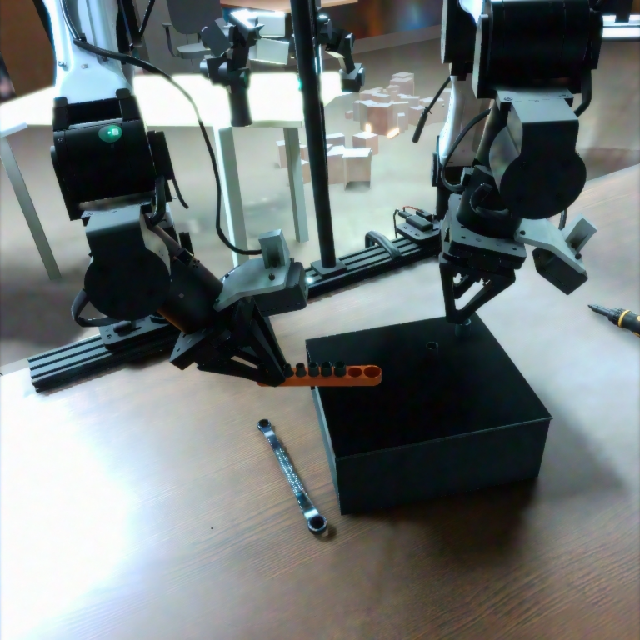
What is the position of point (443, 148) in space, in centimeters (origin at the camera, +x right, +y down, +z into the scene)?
(18.4, -25.4, 83.5)

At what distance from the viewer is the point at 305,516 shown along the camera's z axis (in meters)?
0.537

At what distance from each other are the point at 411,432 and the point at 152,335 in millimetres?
408

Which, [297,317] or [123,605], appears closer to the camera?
[123,605]

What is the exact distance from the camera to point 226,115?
6.139 ft

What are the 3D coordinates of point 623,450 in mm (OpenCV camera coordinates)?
(312, 134, 579)

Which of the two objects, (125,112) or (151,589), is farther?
(151,589)

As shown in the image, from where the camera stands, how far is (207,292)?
482 mm

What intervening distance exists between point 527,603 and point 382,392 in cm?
21.5

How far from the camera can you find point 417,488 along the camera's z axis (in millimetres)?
537

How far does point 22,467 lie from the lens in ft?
2.056

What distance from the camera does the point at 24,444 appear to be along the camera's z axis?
65.6 cm

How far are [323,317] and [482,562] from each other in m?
0.418

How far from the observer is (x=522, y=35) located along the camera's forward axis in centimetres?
40.0

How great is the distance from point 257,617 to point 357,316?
0.445m

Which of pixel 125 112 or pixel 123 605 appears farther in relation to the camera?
pixel 123 605

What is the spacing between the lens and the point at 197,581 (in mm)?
498
